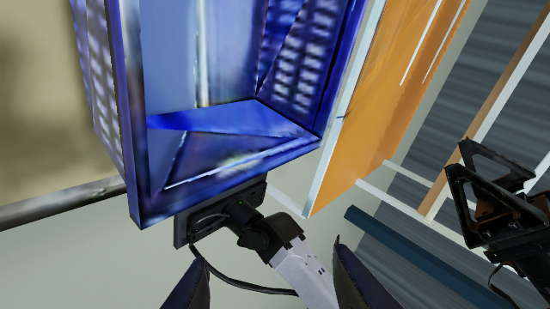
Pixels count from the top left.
How far must I push the gripper forward so the fingertips line up with point (296, 68), in inches? Just the number. 13.1
left or right of the jaws: point (272, 110) right
How much left-right adjustment before the fingers are lined up with point (287, 15), in inches? 1.5 to the right
lateral delta fingertips to point (296, 68)
(in inches) 2.0 to the right
